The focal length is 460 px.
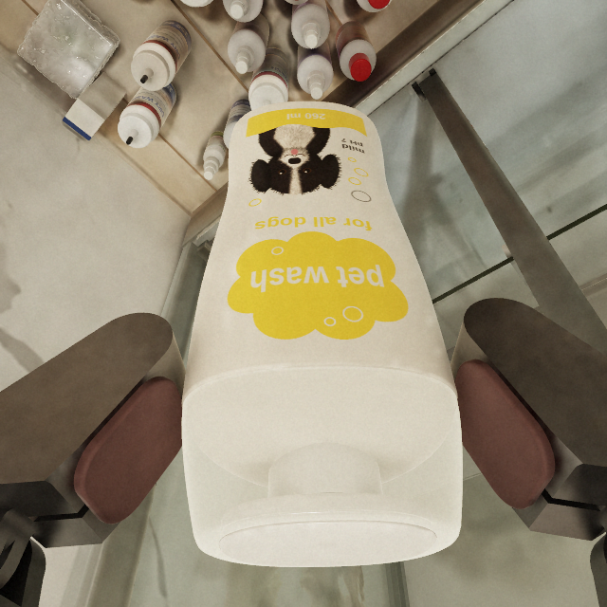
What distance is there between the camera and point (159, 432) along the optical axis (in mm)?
114

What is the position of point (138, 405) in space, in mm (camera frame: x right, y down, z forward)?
(-37, 23, 103)

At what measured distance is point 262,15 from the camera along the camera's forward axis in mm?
642

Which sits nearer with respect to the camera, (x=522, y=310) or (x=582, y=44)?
(x=522, y=310)

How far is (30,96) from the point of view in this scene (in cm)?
69.2

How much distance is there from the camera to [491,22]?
0.553 meters

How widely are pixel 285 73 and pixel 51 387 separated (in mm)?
612

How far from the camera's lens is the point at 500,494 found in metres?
0.112

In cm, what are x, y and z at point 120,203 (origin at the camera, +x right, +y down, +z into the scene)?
(-29.1, -15.9, 73.3)

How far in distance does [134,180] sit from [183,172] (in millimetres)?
84

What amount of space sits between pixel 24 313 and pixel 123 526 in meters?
0.256

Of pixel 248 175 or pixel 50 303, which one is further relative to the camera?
pixel 50 303

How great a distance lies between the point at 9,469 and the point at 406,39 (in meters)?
0.700

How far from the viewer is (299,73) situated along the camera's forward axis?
0.587 m

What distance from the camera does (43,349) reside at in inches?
20.05

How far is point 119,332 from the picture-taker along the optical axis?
0.116 meters

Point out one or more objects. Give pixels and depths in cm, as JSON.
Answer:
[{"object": "red topped bottle", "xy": [351, 37], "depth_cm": 59.1}, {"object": "white squeeze bottle", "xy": [137, 120], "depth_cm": 59.6}, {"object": "translucent block", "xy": [64, 36], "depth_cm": 63.5}, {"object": "yellow label bottle", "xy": [313, 283], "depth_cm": 12.7}]

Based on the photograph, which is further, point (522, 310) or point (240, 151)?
point (240, 151)
